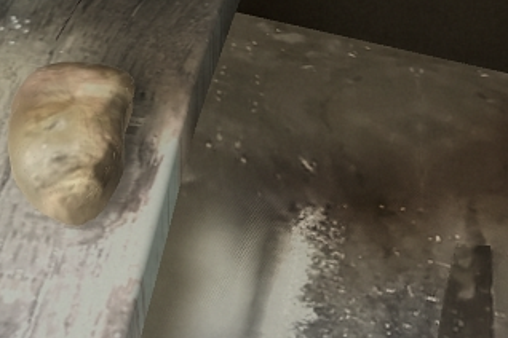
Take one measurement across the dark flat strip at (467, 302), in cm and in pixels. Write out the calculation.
Real span ≈ 2.0 cm
Edge pixels: (442, 301), (490, 304)
Apparent span = √((490 - 442)² + (304 - 301)²) = 48 px
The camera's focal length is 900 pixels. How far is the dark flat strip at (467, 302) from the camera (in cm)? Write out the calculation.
Depth = focal length × real span / apparent span = 900 × 2.0 / 48 = 37.5 cm
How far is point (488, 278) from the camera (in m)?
0.385
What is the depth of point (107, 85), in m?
0.279
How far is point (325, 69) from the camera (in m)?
0.469
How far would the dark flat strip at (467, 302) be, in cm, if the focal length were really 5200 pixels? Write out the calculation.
Depth = focal length × real span / apparent span = 5200 × 2.0 / 48 = 216.7 cm
